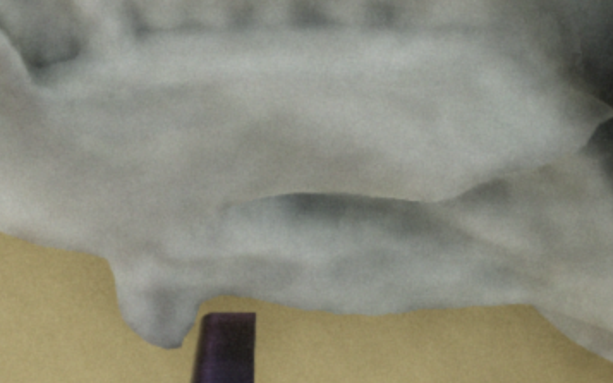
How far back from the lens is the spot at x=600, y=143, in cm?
about 11.5 cm
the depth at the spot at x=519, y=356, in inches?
about 7.8 in
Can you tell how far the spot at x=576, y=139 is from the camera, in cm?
about 11.0 cm
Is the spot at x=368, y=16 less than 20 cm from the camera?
yes
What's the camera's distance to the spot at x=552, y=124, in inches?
about 4.3 in
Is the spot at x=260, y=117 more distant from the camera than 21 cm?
no
